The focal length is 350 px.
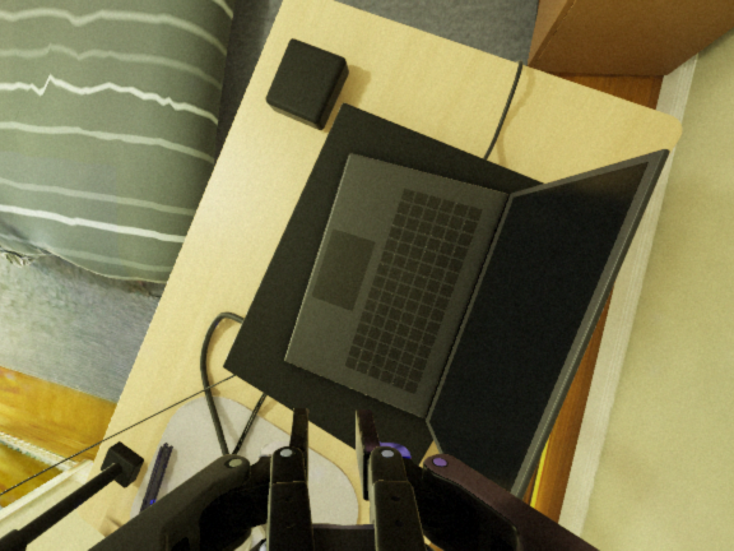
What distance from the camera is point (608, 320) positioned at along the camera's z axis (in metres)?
1.426

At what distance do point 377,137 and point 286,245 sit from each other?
21.7cm

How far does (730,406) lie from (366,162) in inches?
40.51

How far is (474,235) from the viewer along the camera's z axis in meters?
0.503

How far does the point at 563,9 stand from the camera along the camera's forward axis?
3.554 feet

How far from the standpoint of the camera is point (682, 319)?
1.105 meters

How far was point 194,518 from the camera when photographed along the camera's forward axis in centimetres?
9.7

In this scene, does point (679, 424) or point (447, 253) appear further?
point (679, 424)

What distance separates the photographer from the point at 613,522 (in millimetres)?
1208

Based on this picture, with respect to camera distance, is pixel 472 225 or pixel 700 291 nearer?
pixel 472 225

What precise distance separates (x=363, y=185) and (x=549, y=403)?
0.356m

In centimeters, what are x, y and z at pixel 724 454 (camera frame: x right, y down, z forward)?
(79.9, 40.6, 90.6)

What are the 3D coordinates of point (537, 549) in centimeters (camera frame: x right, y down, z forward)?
(4.2, 6.9, 9.4)

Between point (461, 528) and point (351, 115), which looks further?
point (351, 115)

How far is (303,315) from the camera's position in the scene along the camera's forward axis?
0.535 m

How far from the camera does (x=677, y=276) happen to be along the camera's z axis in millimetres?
1157

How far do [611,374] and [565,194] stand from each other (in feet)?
4.124

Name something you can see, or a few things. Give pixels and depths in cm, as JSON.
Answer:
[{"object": "laptop", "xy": [526, 373], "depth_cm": 32.8}]
